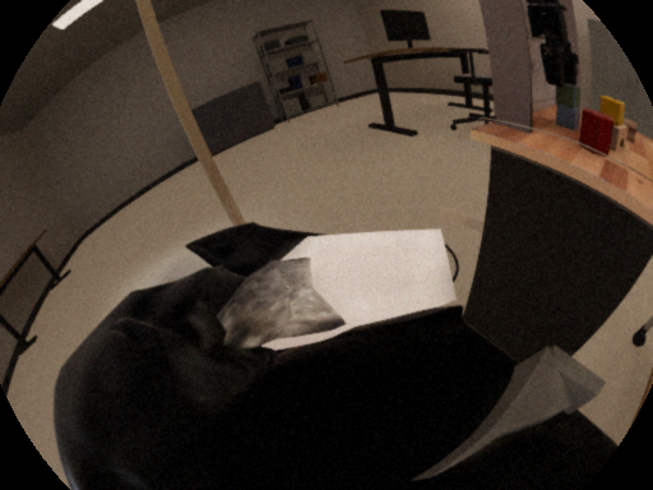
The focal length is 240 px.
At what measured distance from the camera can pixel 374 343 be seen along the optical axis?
84mm

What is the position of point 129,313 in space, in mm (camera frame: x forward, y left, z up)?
(129, 140, -48)

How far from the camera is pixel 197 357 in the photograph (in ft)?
0.287

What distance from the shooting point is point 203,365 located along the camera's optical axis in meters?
0.083

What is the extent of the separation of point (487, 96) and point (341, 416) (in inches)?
87.40

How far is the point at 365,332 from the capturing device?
0.091 m

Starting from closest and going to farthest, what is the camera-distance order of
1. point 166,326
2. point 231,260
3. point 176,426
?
point 176,426
point 166,326
point 231,260

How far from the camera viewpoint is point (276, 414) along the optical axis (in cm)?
7.0

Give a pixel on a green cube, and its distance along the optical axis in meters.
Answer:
[561,98], 0.163 meters

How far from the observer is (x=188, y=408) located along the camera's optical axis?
2.44 inches

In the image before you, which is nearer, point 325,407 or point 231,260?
point 325,407

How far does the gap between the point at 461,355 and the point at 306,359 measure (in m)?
0.057

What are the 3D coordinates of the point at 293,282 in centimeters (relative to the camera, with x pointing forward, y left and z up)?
(10.5, 1.4, -1.6)

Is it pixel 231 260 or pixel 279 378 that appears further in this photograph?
pixel 231 260

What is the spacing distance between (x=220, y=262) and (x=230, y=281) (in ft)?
0.150

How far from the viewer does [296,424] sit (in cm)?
6.6

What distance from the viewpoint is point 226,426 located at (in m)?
0.061
